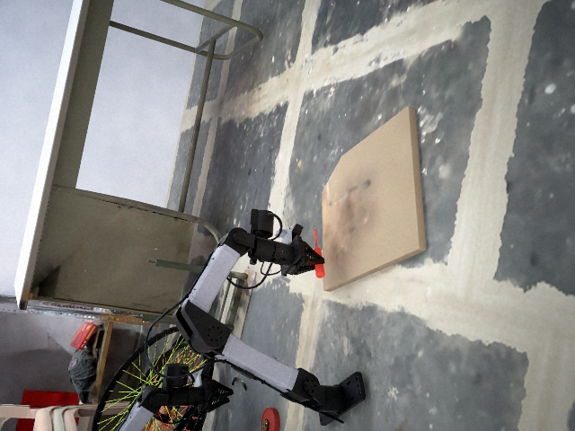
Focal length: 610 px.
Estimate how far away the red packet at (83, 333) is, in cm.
320.2
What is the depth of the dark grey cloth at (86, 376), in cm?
286.9
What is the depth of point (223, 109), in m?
2.861
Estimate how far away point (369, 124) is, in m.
1.659
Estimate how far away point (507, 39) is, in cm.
124.2
